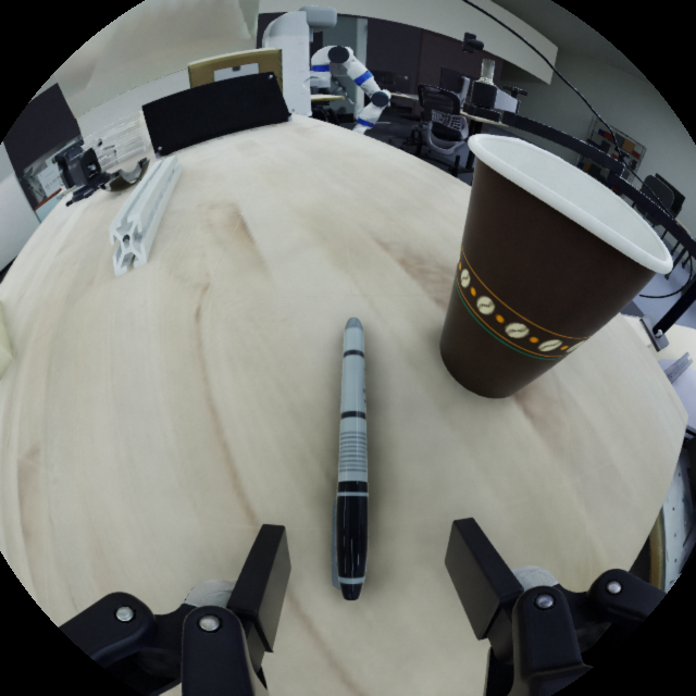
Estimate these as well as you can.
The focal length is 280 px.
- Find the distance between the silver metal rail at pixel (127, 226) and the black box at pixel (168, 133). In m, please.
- That's roughly 0.456 m.
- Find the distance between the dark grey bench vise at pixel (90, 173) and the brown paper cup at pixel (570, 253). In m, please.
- That's roughly 0.821 m.
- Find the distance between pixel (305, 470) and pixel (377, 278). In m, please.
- That's roughly 0.127 m.
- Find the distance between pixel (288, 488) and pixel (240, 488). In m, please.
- That's roughly 0.022 m.
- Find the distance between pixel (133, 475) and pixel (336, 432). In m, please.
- That's roughly 0.111 m.
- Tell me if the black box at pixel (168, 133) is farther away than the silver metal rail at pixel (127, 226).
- yep
